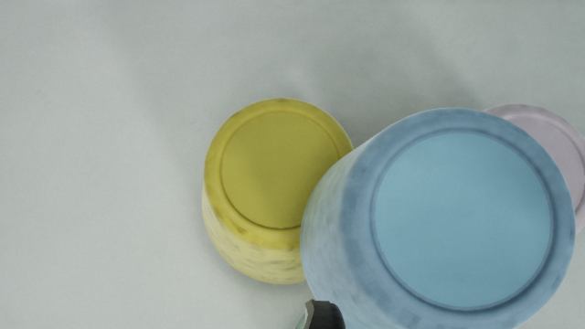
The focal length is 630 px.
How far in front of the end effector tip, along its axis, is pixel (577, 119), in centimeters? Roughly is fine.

roughly 21 centimeters

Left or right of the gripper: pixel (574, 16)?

right

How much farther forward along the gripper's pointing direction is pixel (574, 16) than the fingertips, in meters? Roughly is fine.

roughly 0.24 meters

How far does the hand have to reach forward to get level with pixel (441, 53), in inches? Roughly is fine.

roughly 9 inches

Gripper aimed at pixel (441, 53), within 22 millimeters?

no

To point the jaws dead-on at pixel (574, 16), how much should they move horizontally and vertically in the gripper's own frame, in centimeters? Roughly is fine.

right 11 centimeters, up 3 centimeters

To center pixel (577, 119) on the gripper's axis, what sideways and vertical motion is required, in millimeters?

right 104 millimeters, down 15 millimeters

